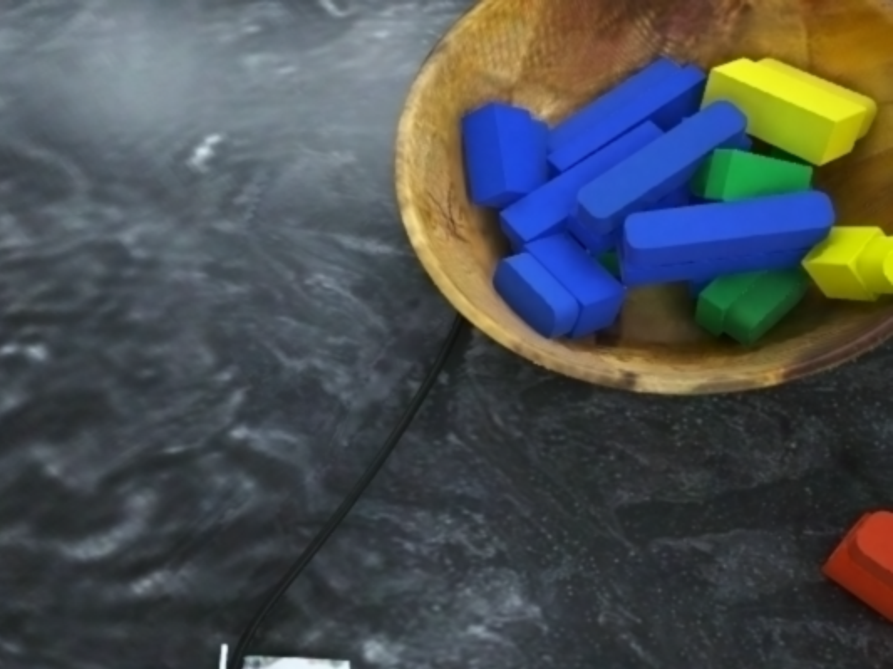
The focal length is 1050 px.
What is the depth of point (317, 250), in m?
0.774
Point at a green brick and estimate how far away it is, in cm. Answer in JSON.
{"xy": [731, 297], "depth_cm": 66.3}
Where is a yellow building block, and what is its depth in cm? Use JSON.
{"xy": [783, 106], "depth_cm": 68.6}
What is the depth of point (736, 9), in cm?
74.4
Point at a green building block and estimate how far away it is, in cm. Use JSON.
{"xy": [739, 166], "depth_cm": 65.3}
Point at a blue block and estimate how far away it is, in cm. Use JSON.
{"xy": [642, 186], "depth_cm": 66.9}
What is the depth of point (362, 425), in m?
0.707
